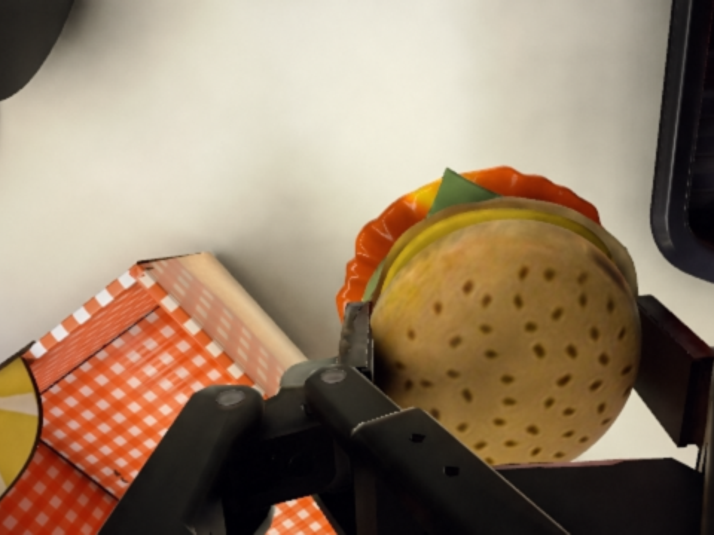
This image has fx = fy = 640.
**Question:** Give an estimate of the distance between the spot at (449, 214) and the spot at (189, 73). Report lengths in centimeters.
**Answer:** 17 centimeters

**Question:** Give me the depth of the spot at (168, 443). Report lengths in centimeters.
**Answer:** 10 centimeters

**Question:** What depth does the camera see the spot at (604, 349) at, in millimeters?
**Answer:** 134 millimeters

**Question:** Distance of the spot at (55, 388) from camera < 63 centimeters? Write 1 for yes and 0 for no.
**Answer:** 1

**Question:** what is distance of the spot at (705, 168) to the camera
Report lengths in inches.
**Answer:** 11 inches

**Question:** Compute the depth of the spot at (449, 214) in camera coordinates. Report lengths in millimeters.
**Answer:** 153 millimeters

